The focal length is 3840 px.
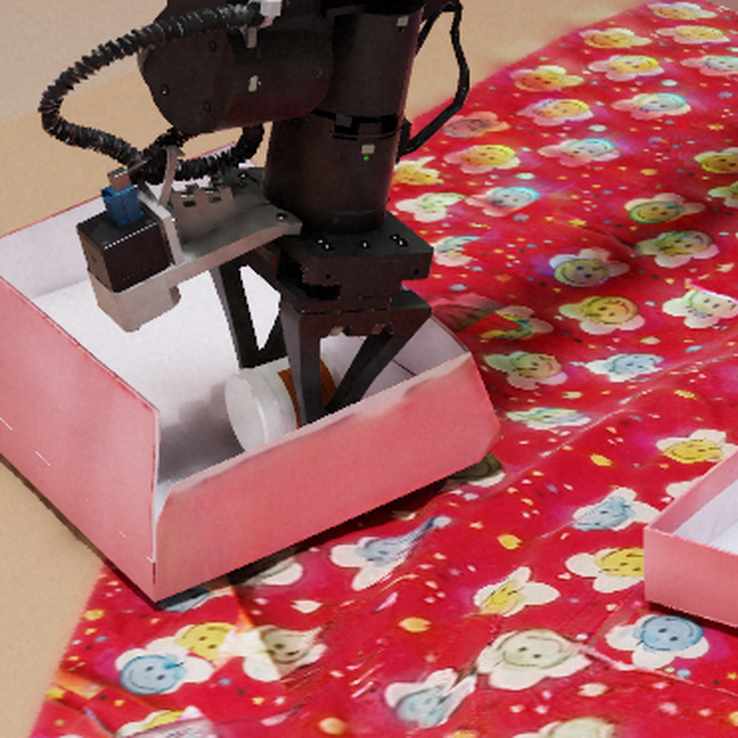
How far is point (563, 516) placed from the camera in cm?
173.3

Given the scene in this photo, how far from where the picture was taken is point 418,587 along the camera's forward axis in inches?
66.21

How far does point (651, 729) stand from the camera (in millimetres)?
1590

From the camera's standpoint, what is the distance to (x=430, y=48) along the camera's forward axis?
2252mm

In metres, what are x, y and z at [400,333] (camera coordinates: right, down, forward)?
(0.014, -0.016, 1.714)

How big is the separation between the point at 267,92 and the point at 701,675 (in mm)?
306

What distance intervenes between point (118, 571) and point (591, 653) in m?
0.231

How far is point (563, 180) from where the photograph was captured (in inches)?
81.84

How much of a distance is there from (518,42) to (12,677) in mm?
714

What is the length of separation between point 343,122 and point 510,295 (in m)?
0.295

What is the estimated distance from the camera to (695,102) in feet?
7.119

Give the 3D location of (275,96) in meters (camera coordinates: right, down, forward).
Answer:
(-0.040, -0.115, 1.627)

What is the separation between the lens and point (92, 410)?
1.714m

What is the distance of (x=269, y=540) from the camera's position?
1709mm

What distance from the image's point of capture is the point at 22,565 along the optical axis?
1.750 m

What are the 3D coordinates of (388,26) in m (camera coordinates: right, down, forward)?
(0.009, -0.148, 1.663)
